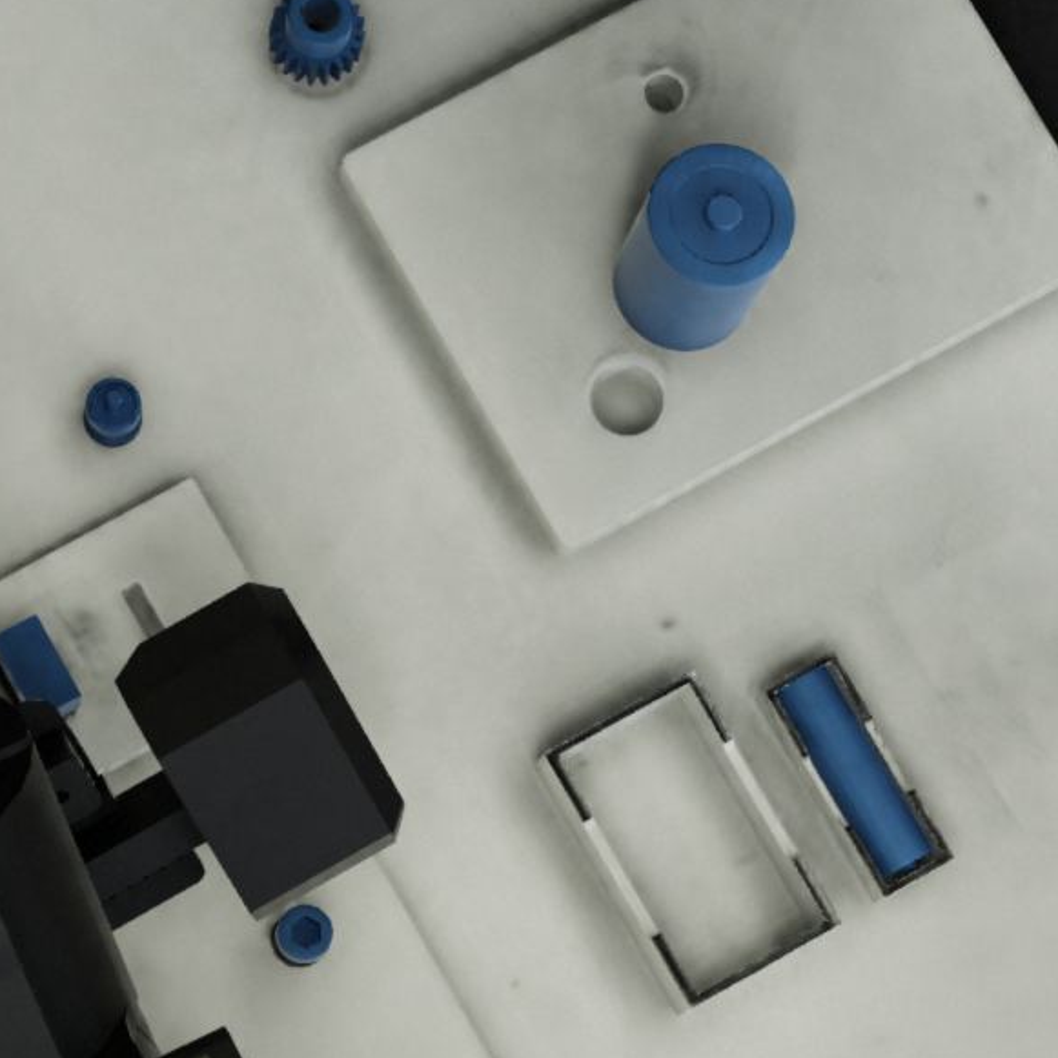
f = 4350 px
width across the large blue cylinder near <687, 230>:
3.2 centimetres
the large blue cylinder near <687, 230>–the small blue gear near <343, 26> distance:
10.7 centimetres
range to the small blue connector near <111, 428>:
98.8 centimetres
